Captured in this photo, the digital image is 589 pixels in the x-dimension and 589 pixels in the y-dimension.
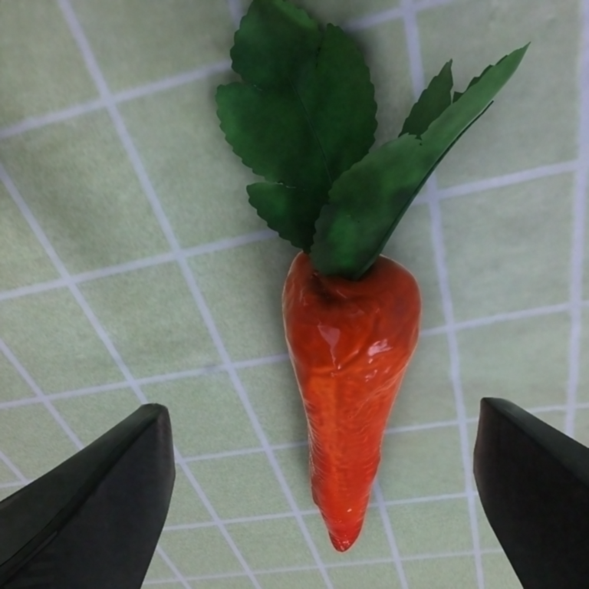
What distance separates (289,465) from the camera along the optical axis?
0.21 meters

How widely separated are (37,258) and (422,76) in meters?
0.13

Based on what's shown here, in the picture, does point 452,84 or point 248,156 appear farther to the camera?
point 248,156

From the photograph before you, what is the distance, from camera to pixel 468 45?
0.379 feet

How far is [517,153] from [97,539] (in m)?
0.13

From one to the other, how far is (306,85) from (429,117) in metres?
0.03

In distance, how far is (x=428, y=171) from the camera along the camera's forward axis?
0.331ft

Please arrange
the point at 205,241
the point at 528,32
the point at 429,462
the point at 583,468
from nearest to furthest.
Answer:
the point at 583,468, the point at 528,32, the point at 205,241, the point at 429,462

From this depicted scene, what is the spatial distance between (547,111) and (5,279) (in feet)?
0.55

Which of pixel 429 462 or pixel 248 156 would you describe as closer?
pixel 248 156

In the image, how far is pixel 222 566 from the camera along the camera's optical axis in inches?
10.03

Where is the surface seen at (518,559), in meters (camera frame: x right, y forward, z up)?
(0.044, 0.095, -0.053)

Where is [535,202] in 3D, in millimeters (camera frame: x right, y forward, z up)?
(68, 136, 26)

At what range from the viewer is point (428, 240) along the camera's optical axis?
14.4 cm

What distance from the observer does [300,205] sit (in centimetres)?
12.5

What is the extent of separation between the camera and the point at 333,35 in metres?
0.11

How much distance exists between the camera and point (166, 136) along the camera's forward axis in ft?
0.43
